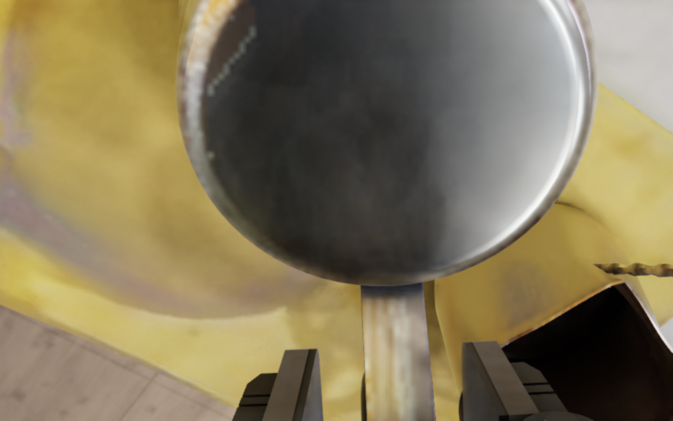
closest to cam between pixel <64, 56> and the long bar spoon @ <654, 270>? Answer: The long bar spoon @ <654, 270> is in front.
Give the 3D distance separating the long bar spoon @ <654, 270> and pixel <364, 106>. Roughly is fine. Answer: The distance is about 10 centimetres.
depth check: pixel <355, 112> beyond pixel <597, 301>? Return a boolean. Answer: False
